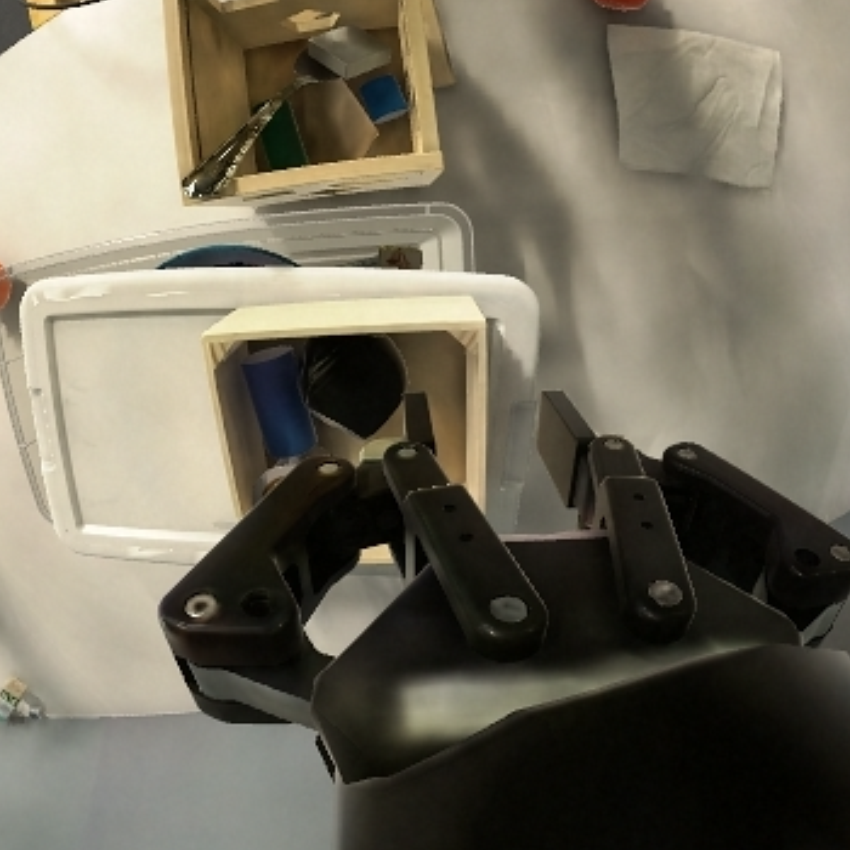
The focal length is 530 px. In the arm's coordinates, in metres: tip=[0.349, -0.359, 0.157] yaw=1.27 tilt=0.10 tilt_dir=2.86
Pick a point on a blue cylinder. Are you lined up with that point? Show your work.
Blue cylinder: at (275, 384)
Going straight down, the gripper lands at: (444, 341)
Offset right in the image ~ -0.091 m
Offset up in the image ~ -0.015 m
Image right, in the arm's axes = (cos(yaw), sin(yaw)) = (cos(1.27), sin(1.27)) = (0.296, 0.955)
Image up, in the arm's axes = (-sin(yaw), cos(yaw)) = (-0.955, 0.296)
Move = offset right * image right + offset up * image up = -0.091 * (0.296, 0.955) + (-0.015) * (-0.955, 0.296) = (-0.013, -0.091) m
Target = tip + move = (0.349, -0.359) + (-0.013, -0.091) = (0.336, -0.450) m
Length of the move = sqrt((-0.013)**2 + (-0.091)**2) = 0.092 m
Lined up (within 0.02 m)? 0.092 >= 0.02, so no
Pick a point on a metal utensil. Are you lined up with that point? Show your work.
Metal utensil: at (205, 185)
Going straight down, the gripper lands at: (444, 341)
Offset right in the image ~ -0.120 m
Offset up in the image ~ 0.091 m
Image right, in the arm's axes = (cos(yaw), sin(yaw)) = (cos(1.27), sin(1.27)) = (0.296, 0.955)
Image up, in the arm's axes = (-sin(yaw), cos(yaw)) = (-0.955, 0.296)
Move = offset right * image right + offset up * image up = -0.120 * (0.296, 0.955) + 0.091 * (-0.955, 0.296) = (-0.122, -0.088) m
Target = tip + move = (0.349, -0.359) + (-0.122, -0.088) = (0.227, -0.447) m
Length of the move = sqrt((-0.122)**2 + (-0.088)**2) = 0.150 m
Lined up (within 0.02 m)? 0.150 >= 0.02, so no
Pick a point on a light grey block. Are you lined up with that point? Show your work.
Light grey block: at (343, 57)
Going straight down, the gripper lands at: (444, 341)
Offset right in the image ~ -0.054 m
Offset up in the image ~ 0.185 m
Image right, in the arm's axes = (cos(yaw), sin(yaw)) = (cos(1.27), sin(1.27)) = (0.296, 0.955)
Image up, in the arm's axes = (-sin(yaw), cos(yaw)) = (-0.955, 0.296)
Move = offset right * image right + offset up * image up = -0.054 * (0.296, 0.955) + 0.185 * (-0.955, 0.296) = (-0.193, 0.003) m
Target = tip + move = (0.349, -0.359) + (-0.193, 0.003) = (0.156, -0.356) m
Length of the move = sqrt((-0.193)**2 + 0.003**2) = 0.193 m
Lined up (within 0.02 m)? 0.193 >= 0.02, so no
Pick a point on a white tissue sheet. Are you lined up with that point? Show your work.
White tissue sheet: at (698, 127)
Going straight down, the gripper lands at: (444, 341)
Offset right in the image ~ 0.235 m
Offset up in the image ~ 0.163 m
Image right, in the arm's axes = (cos(yaw), sin(yaw)) = (cos(1.27), sin(1.27)) = (0.296, 0.955)
Image up, in the arm's axes = (-sin(yaw), cos(yaw)) = (-0.955, 0.296)
Move = offset right * image right + offset up * image up = 0.235 * (0.296, 0.955) + 0.163 * (-0.955, 0.296) = (-0.086, 0.273) m
Target = tip + move = (0.349, -0.359) + (-0.086, 0.273) = (0.263, -0.086) m
Length of the move = sqrt((-0.086)**2 + 0.273**2) = 0.286 m
Lined up (within 0.02 m)? 0.286 >= 0.02, so no
